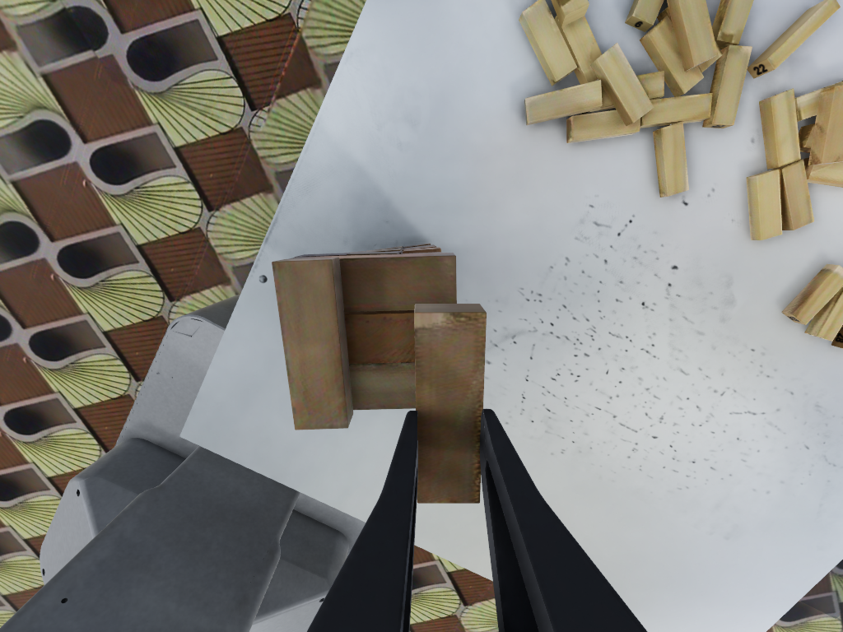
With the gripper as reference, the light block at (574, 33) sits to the right.
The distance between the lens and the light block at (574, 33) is 246 mm.
